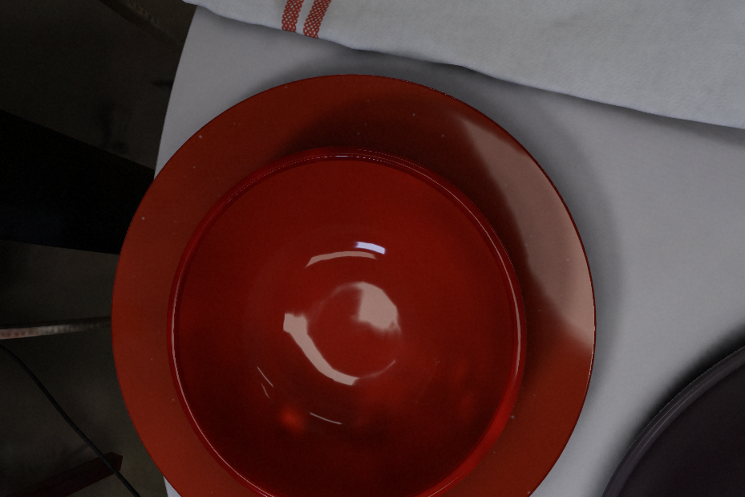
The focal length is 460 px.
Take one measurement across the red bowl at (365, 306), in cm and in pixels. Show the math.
Real size ≈ 16.3 cm
Edges: (166, 333), (526, 333)
Size in the image = 526 - 166 = 360 px
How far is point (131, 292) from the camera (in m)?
0.266
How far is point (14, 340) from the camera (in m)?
1.225
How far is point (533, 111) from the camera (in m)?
0.237
